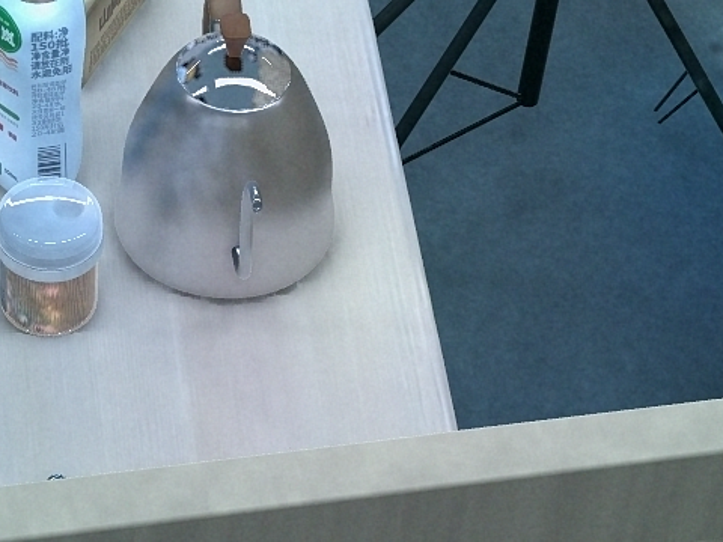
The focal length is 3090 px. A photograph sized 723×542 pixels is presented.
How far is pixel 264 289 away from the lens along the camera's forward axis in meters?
2.13

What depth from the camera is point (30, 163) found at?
2154mm

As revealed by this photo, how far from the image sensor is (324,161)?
6.935 feet

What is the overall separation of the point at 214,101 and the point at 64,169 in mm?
165

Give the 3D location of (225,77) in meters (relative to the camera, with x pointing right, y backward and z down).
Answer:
(-0.091, -2.054, -0.129)

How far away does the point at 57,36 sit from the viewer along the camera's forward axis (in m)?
2.07

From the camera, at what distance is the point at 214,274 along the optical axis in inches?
83.20

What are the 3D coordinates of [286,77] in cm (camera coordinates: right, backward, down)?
(-5.0, -207.3, -13.0)

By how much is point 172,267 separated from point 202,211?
0.198ft

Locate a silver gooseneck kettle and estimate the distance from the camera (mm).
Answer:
(210, 176), 2066 mm

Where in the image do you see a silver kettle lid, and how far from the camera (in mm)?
[216,63], 2059 mm

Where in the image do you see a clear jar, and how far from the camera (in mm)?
(71,309), 2083 mm

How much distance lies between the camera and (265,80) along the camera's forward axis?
2060mm

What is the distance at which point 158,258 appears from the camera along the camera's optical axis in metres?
2.12

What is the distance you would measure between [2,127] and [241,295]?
0.673 feet

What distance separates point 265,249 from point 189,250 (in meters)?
0.05

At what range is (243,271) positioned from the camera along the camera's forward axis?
2.06m
